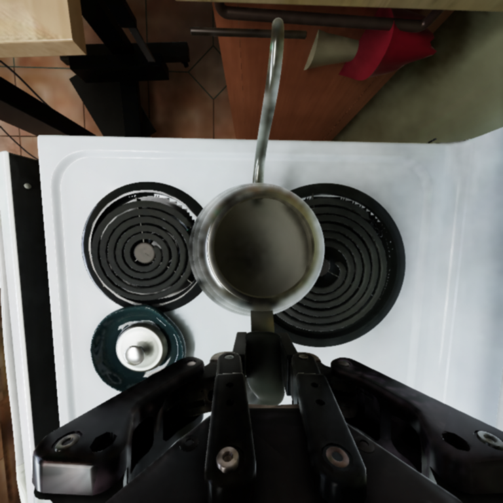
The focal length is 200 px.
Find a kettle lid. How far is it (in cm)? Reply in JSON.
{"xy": [140, 342], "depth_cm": 29.6}
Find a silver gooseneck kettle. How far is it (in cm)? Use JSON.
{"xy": [251, 274], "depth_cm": 23.7}
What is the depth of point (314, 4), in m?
0.31
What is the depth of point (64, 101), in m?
1.10
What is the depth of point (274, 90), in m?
0.14
